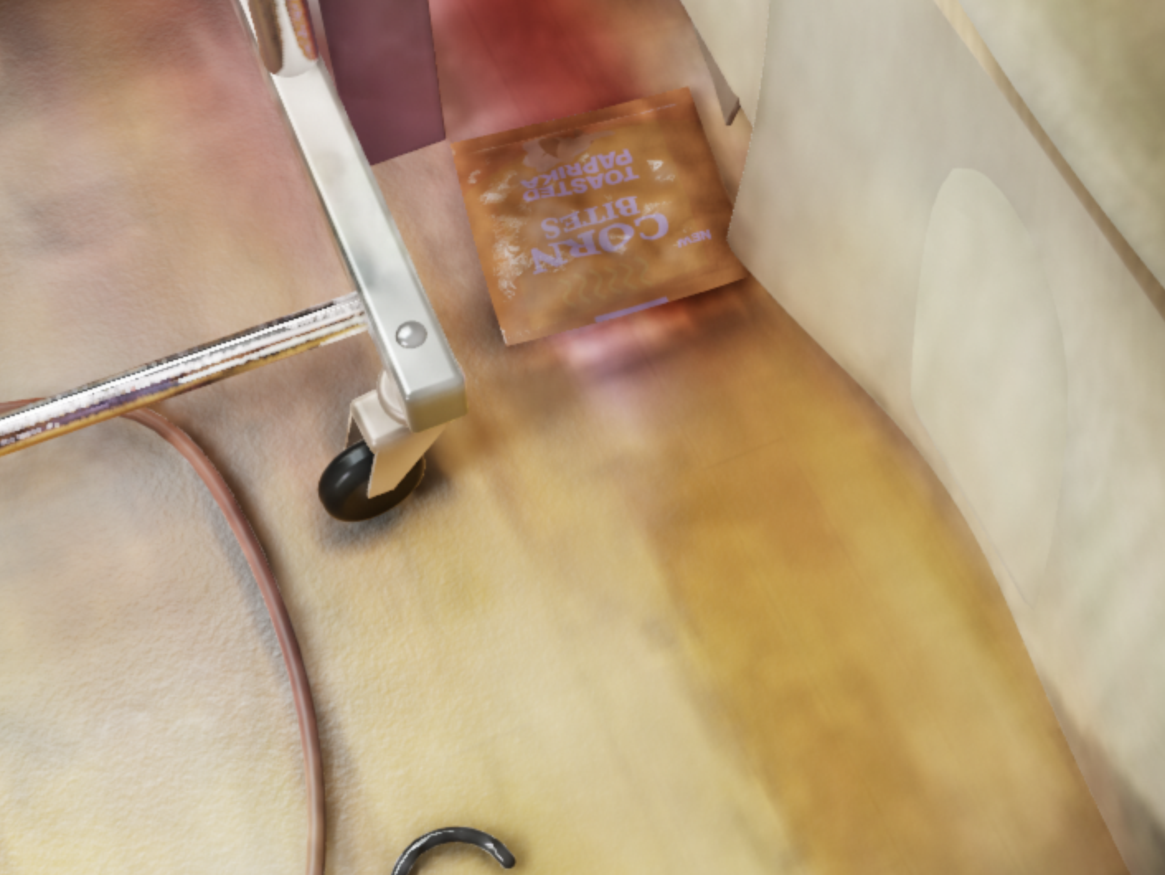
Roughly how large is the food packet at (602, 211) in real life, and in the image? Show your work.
Physical span ≈ 12.1 cm
Edge pixels: (477, 245), (722, 180)
Span in the image = √((722 − 477)² + (245 − 180)²) = 253 px
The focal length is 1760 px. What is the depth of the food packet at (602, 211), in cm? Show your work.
Distance from the camera = focal length × physical span / span in the image = 1760 × 12.1 / 253 = 84.2 cm
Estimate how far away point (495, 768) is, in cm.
73.9
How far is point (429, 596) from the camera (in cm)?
77.9
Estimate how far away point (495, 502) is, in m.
0.797
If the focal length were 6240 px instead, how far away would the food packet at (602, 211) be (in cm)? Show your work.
Distance from the camera = focal length × physical span / span in the image = 6240 × 12.1 / 253 = 298.4 cm
